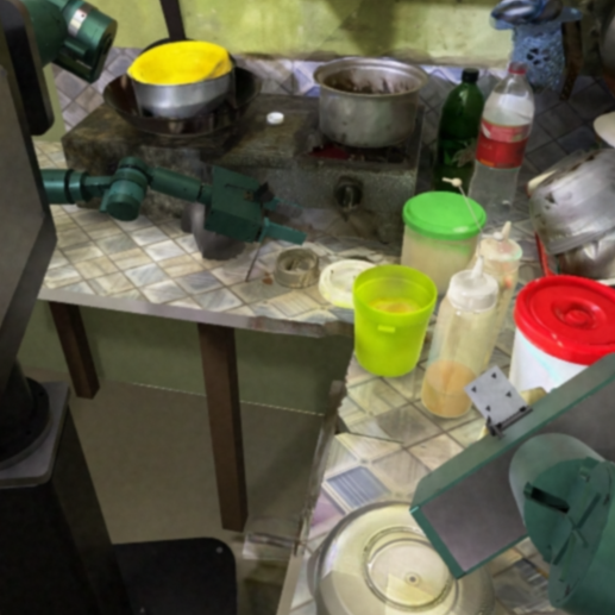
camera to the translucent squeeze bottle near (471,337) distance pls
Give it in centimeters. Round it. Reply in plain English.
I'd estimate 83 cm.

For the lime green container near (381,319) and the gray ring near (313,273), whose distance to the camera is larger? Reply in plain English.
My answer is the gray ring.

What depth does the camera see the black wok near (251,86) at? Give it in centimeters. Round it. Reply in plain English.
It's about 131 cm away.

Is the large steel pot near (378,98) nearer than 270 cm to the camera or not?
Yep

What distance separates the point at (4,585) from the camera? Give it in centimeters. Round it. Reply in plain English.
I'd estimate 83 cm.

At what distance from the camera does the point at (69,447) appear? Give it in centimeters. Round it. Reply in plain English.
Roughly 81 cm.

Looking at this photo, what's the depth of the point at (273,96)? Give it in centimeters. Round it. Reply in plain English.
About 142 cm.

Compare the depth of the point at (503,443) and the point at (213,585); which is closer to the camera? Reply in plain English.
The point at (503,443).

